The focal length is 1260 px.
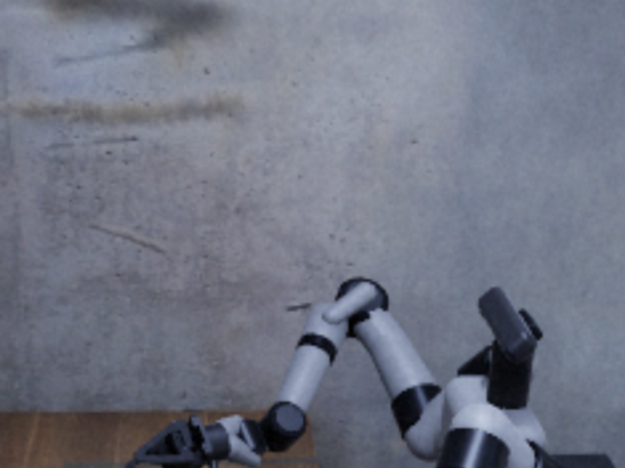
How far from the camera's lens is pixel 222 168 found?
2.515 m

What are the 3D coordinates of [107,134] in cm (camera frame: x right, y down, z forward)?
(-39.0, -18.9, 247.6)

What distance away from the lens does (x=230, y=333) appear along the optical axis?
8.635 ft

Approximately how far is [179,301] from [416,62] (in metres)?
0.681

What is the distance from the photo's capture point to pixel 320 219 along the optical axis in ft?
8.415

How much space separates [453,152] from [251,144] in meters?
0.404

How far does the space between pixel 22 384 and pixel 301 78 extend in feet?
2.806

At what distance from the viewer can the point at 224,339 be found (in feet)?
8.644

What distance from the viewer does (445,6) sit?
244.2cm

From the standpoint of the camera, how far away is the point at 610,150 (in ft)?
8.412

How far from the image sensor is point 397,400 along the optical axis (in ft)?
6.496

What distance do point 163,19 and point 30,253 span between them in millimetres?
535

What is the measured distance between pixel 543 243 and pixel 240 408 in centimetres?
73.5

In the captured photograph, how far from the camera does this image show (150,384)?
2655mm

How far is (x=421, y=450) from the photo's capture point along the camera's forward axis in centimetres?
193.6

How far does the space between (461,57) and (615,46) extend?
31.2 centimetres

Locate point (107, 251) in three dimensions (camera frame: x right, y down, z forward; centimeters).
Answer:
(-40.6, 3.6, 255.3)

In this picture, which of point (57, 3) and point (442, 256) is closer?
point (57, 3)

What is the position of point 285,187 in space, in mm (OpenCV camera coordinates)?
(-52, -92, 2537)
